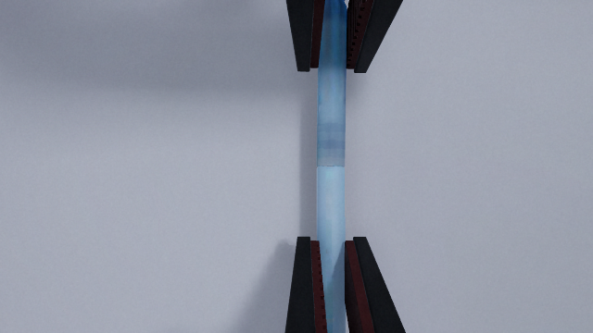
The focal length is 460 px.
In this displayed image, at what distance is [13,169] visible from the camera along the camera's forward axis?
192mm

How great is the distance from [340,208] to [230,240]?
0.054 metres

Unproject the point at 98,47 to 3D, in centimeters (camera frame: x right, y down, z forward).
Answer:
(-8.4, -5.1, 19.5)

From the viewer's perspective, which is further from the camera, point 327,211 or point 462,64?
point 462,64

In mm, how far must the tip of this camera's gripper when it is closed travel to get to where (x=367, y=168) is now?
49

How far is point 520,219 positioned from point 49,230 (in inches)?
7.72

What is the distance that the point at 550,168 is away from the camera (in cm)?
19.1

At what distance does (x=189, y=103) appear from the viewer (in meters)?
0.194

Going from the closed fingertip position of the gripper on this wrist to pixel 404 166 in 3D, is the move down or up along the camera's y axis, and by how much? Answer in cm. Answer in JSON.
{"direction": "up", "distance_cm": 3.7}

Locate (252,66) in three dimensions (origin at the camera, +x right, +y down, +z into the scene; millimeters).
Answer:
(-19, -43, 194)

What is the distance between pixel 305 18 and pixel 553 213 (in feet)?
0.442

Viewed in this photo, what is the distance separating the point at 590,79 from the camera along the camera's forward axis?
0.635 feet

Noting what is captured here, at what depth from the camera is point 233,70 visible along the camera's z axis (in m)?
0.194

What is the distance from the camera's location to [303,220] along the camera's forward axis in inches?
7.50

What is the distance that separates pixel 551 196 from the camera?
0.626 feet

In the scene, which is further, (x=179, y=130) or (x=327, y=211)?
(x=179, y=130)

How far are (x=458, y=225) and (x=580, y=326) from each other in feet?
0.211

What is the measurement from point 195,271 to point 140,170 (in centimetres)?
4.8

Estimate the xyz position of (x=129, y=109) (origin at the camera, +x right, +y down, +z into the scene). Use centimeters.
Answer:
(-7.1, -2.4, 19.4)

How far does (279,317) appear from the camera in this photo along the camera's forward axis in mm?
188

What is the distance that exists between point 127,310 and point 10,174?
2.97 inches

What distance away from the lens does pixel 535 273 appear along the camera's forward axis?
0.620 ft

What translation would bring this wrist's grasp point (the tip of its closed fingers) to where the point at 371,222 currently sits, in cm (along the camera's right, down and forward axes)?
(1.9, -1.3, 2.8)

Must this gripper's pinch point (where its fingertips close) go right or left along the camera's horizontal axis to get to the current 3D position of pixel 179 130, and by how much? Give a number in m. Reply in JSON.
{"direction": "left", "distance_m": 0.062}

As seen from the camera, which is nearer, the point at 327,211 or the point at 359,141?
the point at 327,211
